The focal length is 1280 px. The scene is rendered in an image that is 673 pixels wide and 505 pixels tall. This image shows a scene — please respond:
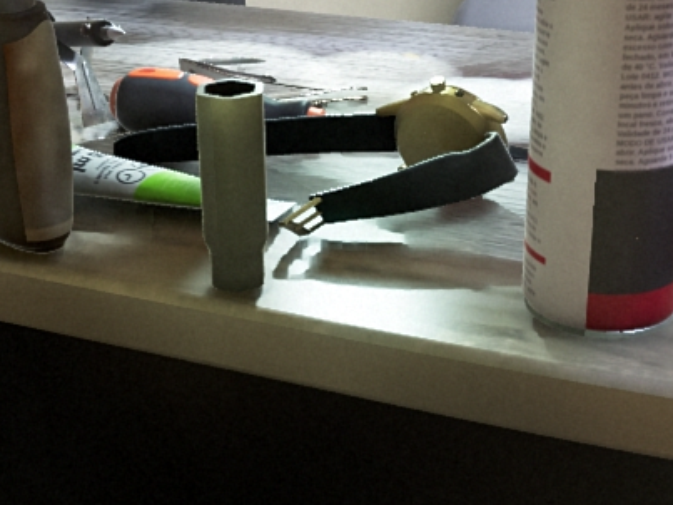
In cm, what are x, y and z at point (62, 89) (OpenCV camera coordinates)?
(-9.5, -5.7, 44.3)

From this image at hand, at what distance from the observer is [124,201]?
50.8 centimetres

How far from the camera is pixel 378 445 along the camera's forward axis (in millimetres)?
456

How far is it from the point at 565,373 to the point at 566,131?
0.236 feet

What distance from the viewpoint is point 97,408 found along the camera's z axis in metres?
0.498

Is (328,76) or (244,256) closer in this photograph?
(244,256)

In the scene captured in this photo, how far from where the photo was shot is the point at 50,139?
1.452 feet

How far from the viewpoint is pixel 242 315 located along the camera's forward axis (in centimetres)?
42.2

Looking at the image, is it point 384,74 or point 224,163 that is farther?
point 384,74

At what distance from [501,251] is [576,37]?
4.48 inches

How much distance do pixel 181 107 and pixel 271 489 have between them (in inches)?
6.85

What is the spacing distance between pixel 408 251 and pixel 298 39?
0.298 m

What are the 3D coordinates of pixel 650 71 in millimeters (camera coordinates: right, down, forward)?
(88, -51, 362)

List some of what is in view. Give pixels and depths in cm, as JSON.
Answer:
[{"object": "gold watch", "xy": [470, 163], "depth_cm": 46.8}]

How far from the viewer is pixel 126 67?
68.1 centimetres

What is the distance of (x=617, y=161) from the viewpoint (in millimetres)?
373

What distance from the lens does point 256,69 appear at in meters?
0.675

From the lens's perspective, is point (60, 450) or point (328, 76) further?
point (328, 76)
